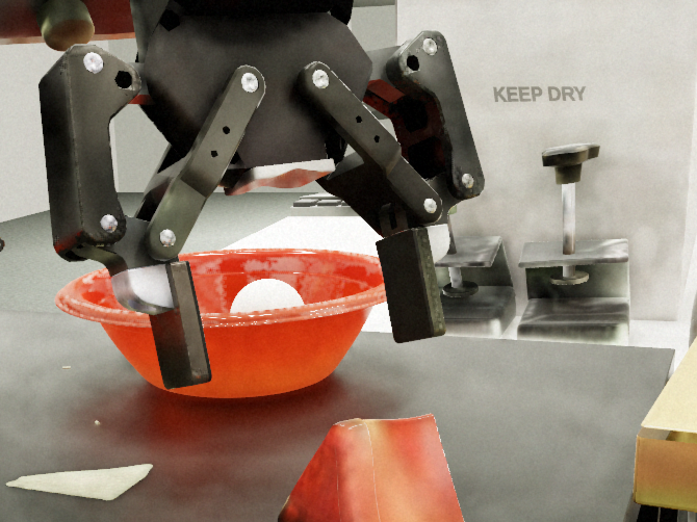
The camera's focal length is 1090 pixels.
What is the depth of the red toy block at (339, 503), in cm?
35.3
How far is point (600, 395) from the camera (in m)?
0.49
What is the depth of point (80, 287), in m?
0.54
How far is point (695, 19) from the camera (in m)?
0.88
